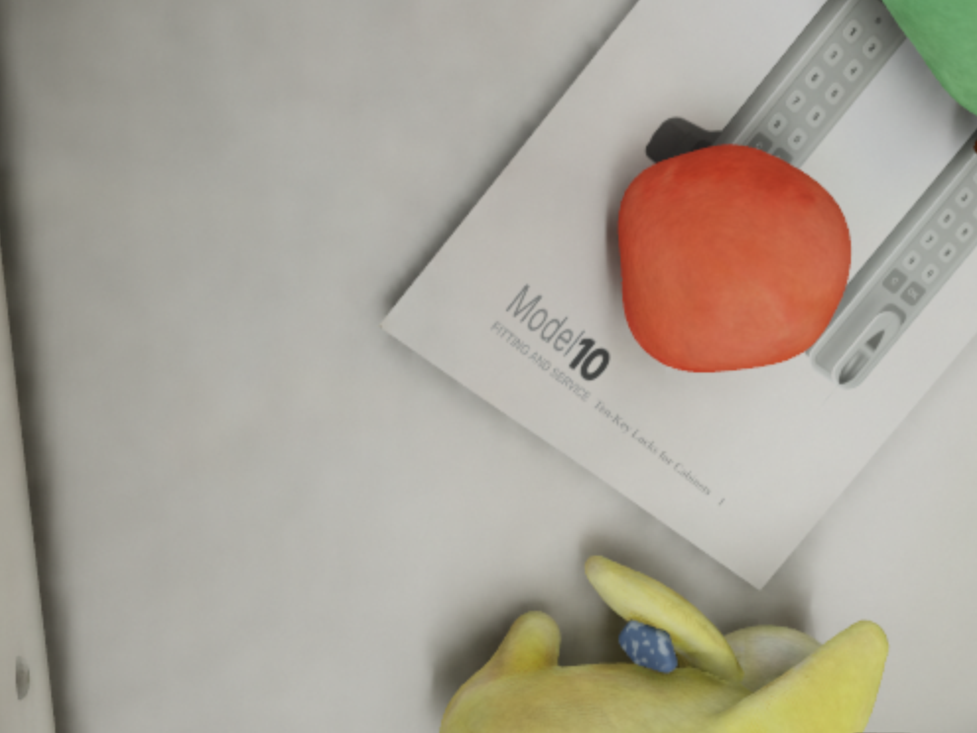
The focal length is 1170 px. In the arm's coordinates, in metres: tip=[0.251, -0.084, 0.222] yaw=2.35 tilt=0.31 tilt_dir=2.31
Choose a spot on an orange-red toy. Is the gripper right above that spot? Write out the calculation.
Orange-red toy: pixel (729, 237)
Going straight down, the gripper lands at: (257, 278)
Gap right in the picture ~ 0.096 m
Gap up in the picture ~ 0.016 m
Picture right, in the arm's axes = (cos(yaw), sin(yaw)) = (cos(2.35), sin(2.35)) = (-0.703, 0.711)
Picture up, in the arm's axes = (-sin(yaw), cos(yaw)) = (-0.711, -0.703)
Move = gap right * picture right + gap up * picture up = 0.096 * (-0.703, 0.711) + 0.016 * (-0.711, -0.703) = (-0.079, 0.057) m
Target = tip + move = (0.251, -0.084) + (-0.079, 0.057) = (0.172, -0.027) m
Distance to move = sqrt((-0.079)**2 + 0.057**2) = 0.097 m
Lined up (within 0.02 m)? 0.097 >= 0.02, so no
